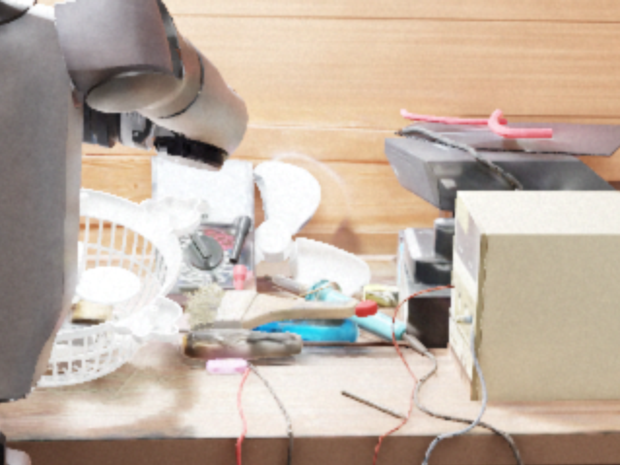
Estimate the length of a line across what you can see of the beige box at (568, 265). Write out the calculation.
Actual size: about 20.1 cm
Edges: (568, 190), (568, 400)
Size in pixels = 400 - 190 = 210 px
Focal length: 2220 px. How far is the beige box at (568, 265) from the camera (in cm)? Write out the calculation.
Depth = focal length * actual size / size in pixels = 2220 * 20.1 / 210 = 212.5 cm
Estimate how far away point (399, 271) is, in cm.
227.6
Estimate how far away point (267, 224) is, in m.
2.26
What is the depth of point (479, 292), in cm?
199.2
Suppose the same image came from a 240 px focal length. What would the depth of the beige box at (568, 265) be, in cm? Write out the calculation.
Depth = focal length * actual size / size in pixels = 240 * 20.1 / 210 = 23.0 cm
